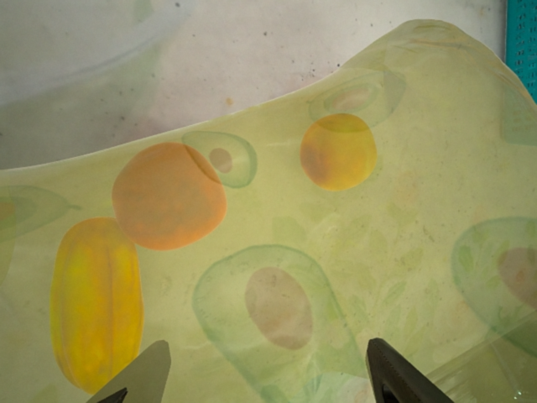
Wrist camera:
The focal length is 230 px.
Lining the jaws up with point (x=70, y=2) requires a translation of 136 millimetres to the left and 162 millimetres up.
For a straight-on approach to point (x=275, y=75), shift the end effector 6 millimetres to the right and 125 millimetres up.
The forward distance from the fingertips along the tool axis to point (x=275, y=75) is 172 millimetres.
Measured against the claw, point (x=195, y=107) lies left.
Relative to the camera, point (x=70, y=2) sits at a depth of 156 millimetres.
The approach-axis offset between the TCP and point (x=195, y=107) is 140 millimetres.
